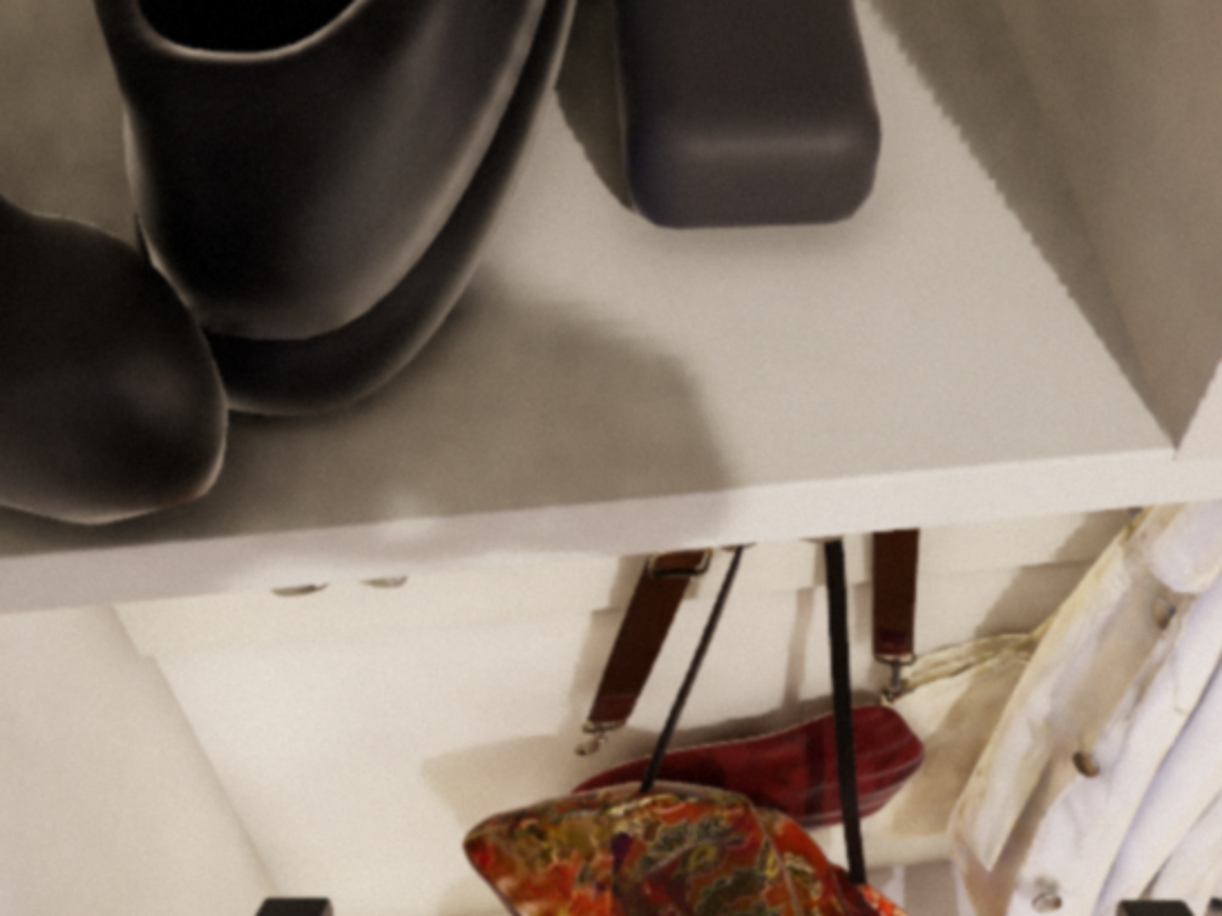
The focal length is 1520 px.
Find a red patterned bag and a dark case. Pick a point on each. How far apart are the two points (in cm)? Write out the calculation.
Red patterned bag: at (874, 912), depth ≈ 96.0 cm
Dark case: at (780, 110), depth ≈ 29.7 cm
Difference across the image ≈ 33.1 cm
Depth difference = 96.0 − 29.7 = 66.3 cm
Straight-line distance = √(difference across the image² + depth difference²) = √(33.1² + 66.3²) = 74.1 cm
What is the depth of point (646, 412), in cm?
29.2
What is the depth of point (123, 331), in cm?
23.7
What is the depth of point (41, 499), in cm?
25.9
